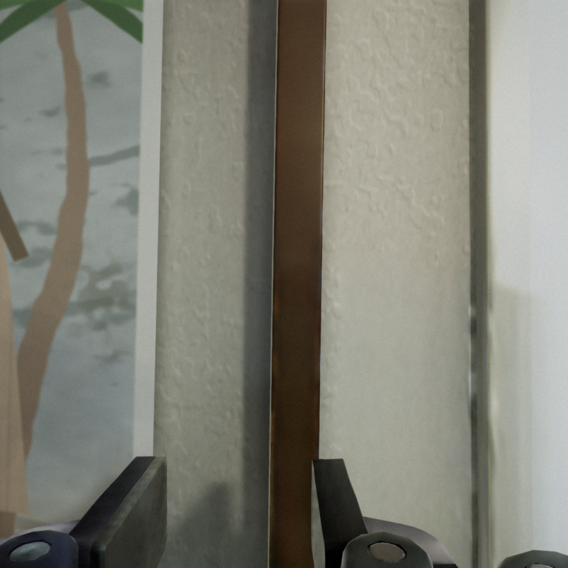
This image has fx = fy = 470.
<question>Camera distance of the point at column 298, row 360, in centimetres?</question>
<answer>15.5 centimetres</answer>
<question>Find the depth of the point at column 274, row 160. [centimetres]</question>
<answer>15.8 centimetres</answer>
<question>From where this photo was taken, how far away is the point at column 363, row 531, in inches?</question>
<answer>2.9 inches</answer>
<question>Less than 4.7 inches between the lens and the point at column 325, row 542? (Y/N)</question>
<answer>Y</answer>
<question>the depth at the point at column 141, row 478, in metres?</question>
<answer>0.093 metres</answer>
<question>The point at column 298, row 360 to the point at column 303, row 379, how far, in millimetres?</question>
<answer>6 millimetres</answer>
